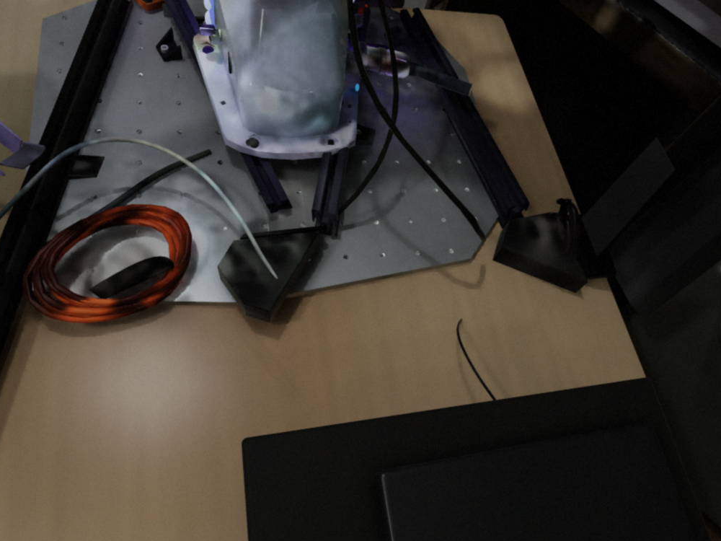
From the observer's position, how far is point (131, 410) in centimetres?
48.8

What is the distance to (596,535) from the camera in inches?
15.62

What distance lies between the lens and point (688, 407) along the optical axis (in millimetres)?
1032

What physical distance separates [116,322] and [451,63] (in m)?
0.523

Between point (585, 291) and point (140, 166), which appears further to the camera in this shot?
point (585, 291)

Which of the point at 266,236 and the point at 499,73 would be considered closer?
the point at 266,236

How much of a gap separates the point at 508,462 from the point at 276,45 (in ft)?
1.382

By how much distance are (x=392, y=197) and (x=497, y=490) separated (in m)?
0.337

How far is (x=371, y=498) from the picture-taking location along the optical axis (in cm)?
40.1

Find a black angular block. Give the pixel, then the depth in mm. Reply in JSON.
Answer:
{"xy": [288, 265], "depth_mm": 523}

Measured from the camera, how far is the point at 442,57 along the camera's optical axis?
2.310 feet

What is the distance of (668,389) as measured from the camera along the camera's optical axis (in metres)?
1.038

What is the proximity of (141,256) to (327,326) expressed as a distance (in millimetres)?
187

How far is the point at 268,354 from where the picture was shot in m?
0.530

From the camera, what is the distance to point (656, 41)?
75.4 centimetres

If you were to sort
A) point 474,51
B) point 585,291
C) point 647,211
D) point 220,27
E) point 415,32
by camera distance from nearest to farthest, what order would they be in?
point 647,211 < point 220,27 < point 585,291 < point 415,32 < point 474,51

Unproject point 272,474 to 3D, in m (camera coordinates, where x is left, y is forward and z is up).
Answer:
(0.061, 0.398, -0.144)

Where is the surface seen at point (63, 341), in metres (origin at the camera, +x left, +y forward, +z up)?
(0.257, 0.503, -0.062)
